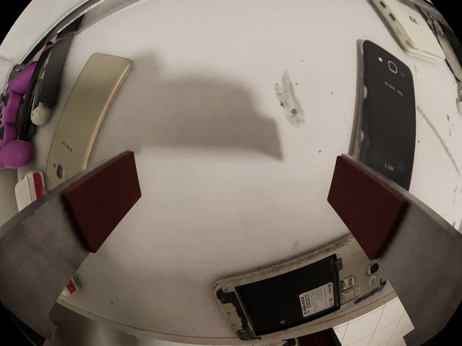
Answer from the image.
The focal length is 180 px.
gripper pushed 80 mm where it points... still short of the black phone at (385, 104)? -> No
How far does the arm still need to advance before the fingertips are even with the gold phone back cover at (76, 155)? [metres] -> Approximately 0.050 m
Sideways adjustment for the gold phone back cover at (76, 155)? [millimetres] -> Left by 150 mm
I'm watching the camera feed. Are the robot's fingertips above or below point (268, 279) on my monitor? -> Above
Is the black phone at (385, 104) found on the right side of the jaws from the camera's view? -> Yes
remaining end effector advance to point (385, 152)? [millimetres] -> Approximately 35 mm
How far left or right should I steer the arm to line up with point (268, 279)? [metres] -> Right by 0.026 m
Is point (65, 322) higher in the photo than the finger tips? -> No
